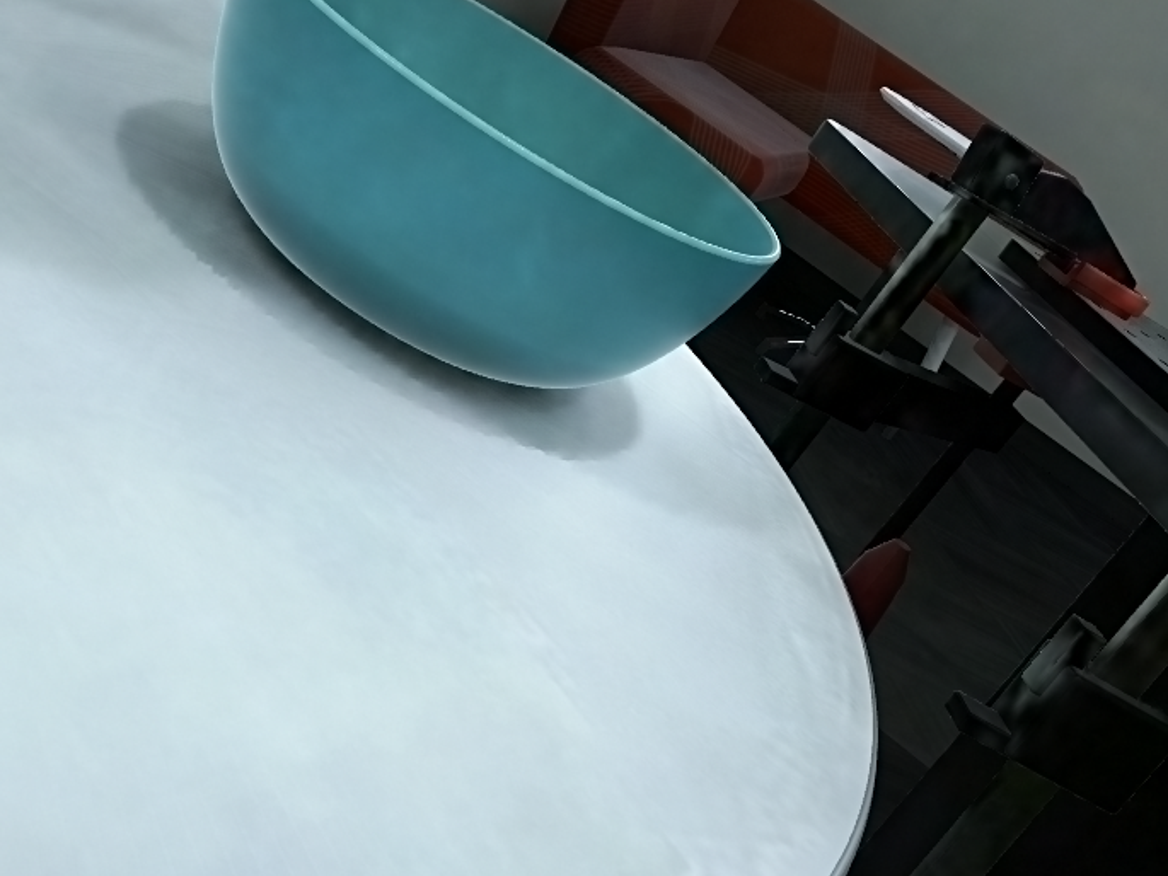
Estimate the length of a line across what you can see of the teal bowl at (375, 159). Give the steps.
Real size ≈ 14.3 cm
Edges: (218, 33), (697, 332)
Size in pixels = √((697 − 218)² + (332 − 33)²) = 565 px
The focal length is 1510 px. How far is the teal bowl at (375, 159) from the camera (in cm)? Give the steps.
Depth = focal length × real size ÷ size in pixels = 1510 × 14.3 ÷ 565 = 38.2 cm
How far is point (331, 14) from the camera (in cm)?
34.8
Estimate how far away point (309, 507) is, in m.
0.296
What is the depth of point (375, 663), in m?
0.262
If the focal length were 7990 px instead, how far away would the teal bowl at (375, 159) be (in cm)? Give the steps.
Depth = focal length × real size ÷ size in pixels = 7990 × 14.3 ÷ 565 = 202.2 cm
